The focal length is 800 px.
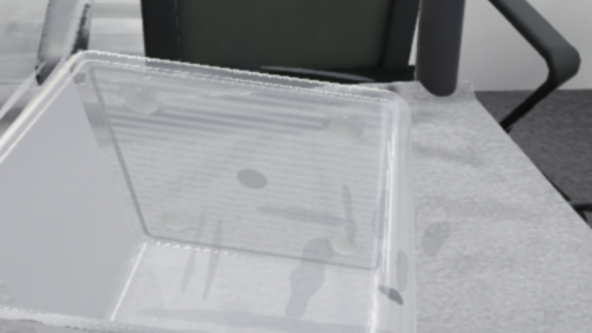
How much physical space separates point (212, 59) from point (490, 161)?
2.614 feet

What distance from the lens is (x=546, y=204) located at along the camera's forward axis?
1.199 ft

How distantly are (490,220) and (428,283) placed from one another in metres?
0.060

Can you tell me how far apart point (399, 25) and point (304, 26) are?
0.138 m

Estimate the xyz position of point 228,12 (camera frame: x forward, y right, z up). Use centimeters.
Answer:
(112.7, -9.1, 21.2)

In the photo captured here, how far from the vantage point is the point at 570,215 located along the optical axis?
1.175 ft

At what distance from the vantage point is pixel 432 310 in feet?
0.963

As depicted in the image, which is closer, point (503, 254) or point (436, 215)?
point (503, 254)

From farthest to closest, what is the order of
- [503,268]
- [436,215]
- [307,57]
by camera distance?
[307,57], [436,215], [503,268]

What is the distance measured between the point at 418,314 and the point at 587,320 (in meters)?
0.065

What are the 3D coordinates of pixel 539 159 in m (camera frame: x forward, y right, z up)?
(1.964, 0.614, 0.018)

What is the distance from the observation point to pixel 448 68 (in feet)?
1.504

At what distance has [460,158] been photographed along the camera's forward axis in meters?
0.402

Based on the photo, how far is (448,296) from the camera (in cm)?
30.1

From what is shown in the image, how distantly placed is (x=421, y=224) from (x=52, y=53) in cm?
57.3

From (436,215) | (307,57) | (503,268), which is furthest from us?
(307,57)

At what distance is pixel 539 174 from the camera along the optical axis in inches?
15.39

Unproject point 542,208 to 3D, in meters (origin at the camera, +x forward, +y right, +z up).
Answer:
(0.362, 0.115, -0.019)

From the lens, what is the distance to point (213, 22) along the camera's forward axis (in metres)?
1.125

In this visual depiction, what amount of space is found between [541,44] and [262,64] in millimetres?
418

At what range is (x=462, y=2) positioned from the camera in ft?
1.448

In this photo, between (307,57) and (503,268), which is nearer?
(503,268)
